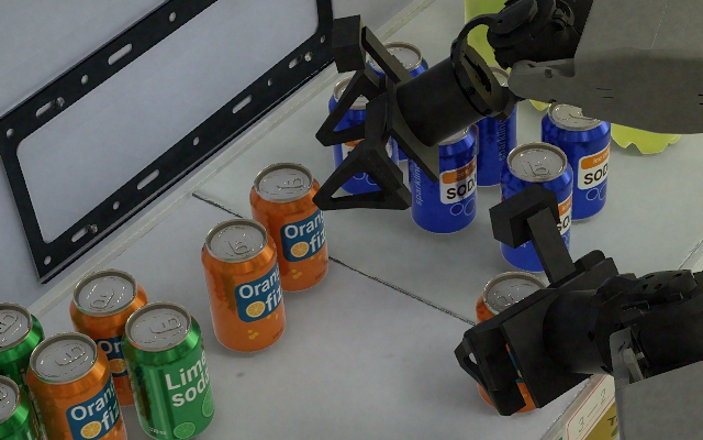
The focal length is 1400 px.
<question>Which is closest to the camera between pixel column 247, row 114 and the black wall bracket at pixel column 23, row 113?
Options: pixel column 247, row 114 | the black wall bracket at pixel column 23, row 113</question>
<answer>the black wall bracket at pixel column 23, row 113</answer>
<question>Which is closest to the camera between pixel column 408, row 111 and pixel column 461, row 147?
Options: pixel column 408, row 111 | pixel column 461, row 147</question>
<answer>pixel column 408, row 111</answer>
<question>How far apart, point to point, are the orange can at pixel column 237, row 303 and the green can at pixel column 147, row 343?
Options: 0.24 m | 0.11 m | 0.50 m</question>
<answer>0.11 m</answer>
<question>What's the depth to the orange can at pixel column 237, row 303?
Options: 0.33 m | 0.63 m | 1.21 m | 2.33 m</question>
<answer>1.21 m</answer>
<question>Estimate how far from the lens the green can at pixel column 147, row 343 is.
Options: 1.88 m | 1.12 m | 5.29 m | 3.16 m</question>
<answer>1.12 m</answer>
<question>What's the camera's distance to pixel column 436, row 141?
Options: 2.07 m | 0.62 m | 1.14 m</question>
<answer>1.14 m</answer>
<question>the depth at pixel column 9, row 364?
Options: 0.78 m | 1.64 m | 1.13 m</question>
<answer>1.13 m</answer>
<question>depth of pixel column 403, row 83
Options: 2.37 m | 1.16 m</question>
<answer>1.16 m</answer>
